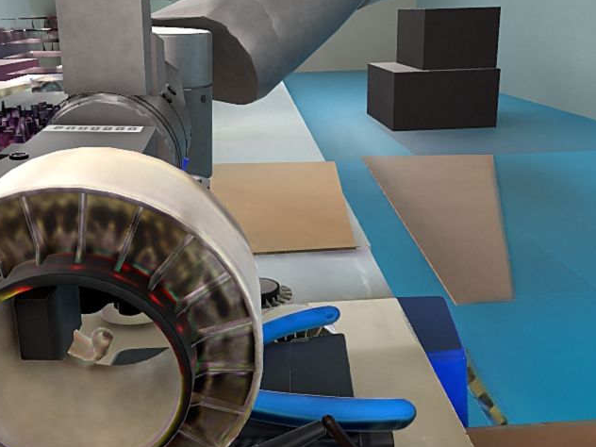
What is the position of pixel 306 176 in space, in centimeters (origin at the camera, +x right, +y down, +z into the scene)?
(1.3, -7.7, 120.2)

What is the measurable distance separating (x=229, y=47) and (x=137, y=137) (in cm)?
16.3

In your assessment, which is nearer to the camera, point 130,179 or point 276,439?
point 130,179

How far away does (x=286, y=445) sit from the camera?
272 mm

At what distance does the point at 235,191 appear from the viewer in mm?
1110

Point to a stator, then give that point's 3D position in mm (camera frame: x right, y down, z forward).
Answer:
(78,418), at (-45, 40, 144)

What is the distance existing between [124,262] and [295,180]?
3.459 ft

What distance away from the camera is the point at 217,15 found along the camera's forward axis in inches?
15.80

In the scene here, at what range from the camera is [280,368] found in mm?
380

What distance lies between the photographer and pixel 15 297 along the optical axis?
0.140m

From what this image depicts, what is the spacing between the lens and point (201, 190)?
144mm

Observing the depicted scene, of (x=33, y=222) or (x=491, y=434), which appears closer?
(x=33, y=222)

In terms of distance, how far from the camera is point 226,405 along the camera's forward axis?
0.446 ft

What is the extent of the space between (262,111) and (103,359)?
153.4 cm

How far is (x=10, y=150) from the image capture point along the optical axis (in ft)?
0.872

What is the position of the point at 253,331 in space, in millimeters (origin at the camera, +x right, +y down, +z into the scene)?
(-8, 20, 133)

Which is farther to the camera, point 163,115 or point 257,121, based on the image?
point 257,121

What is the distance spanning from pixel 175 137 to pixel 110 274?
181mm
